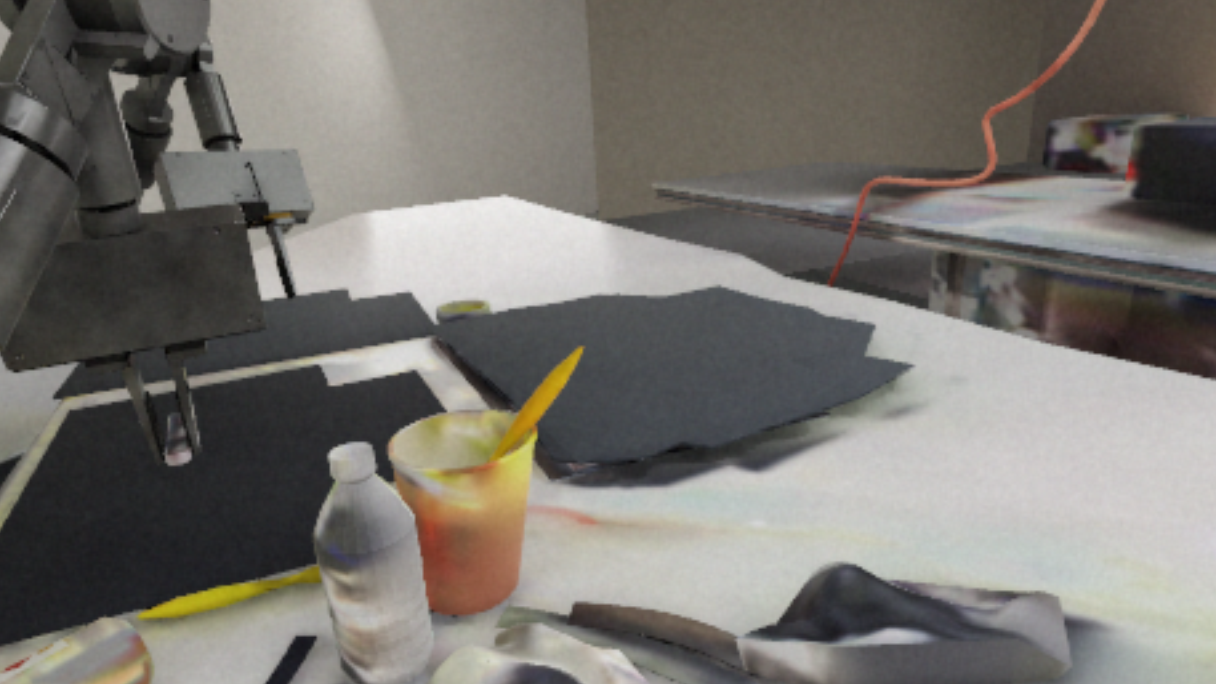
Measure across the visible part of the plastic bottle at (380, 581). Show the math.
Actual size ≈ 6.4 cm
Endpoints: (324, 591), (422, 574)
Size in pixels = √((422 − 324)² + (591 − 574)²) = 99 px
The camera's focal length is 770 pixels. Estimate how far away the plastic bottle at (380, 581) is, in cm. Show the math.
Distance from the camera = focal length × actual size / size in pixels = 770 × 6.4 / 99 = 49.8 cm
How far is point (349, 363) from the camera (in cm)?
124.5
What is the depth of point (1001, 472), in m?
0.76
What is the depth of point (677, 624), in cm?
57.2
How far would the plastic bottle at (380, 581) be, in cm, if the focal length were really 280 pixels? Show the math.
Distance from the camera = focal length × actual size / size in pixels = 280 × 6.4 / 99 = 18.1 cm
